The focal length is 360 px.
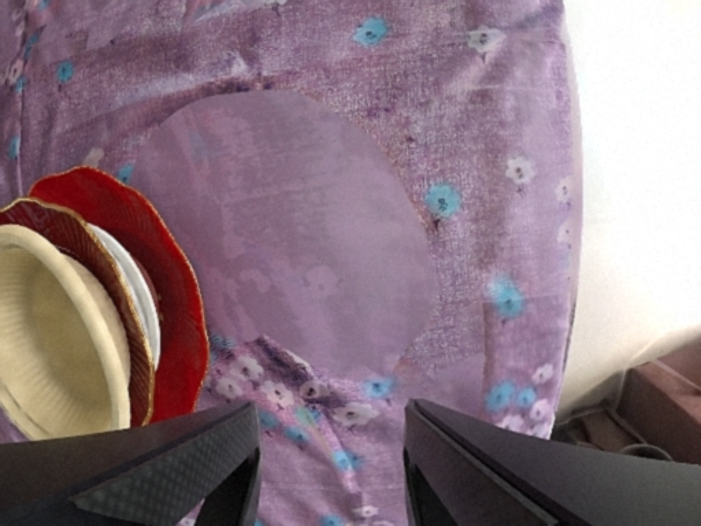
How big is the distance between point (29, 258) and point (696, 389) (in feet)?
5.311

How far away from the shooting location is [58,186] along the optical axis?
0.201 metres

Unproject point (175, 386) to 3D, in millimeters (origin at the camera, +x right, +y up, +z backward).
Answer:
(-136, -97, -247)

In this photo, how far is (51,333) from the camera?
0.186 metres

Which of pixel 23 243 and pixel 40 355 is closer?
pixel 23 243

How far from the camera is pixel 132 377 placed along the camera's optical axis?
7.39 inches

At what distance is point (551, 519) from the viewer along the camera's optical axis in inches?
0.70

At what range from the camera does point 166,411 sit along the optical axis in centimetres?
23.6

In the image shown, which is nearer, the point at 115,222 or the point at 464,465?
the point at 464,465

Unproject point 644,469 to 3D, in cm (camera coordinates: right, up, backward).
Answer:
(2.6, -1.8, -2.1)

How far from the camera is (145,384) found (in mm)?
175

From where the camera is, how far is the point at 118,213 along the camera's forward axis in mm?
233

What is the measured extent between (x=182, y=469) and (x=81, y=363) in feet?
0.751

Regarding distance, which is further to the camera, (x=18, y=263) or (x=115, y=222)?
(x=115, y=222)

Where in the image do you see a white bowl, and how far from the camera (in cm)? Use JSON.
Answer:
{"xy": [148, 296], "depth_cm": 20.4}

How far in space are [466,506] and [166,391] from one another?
0.920ft

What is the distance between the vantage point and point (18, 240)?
12.6cm

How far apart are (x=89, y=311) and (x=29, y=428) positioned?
0.135 metres
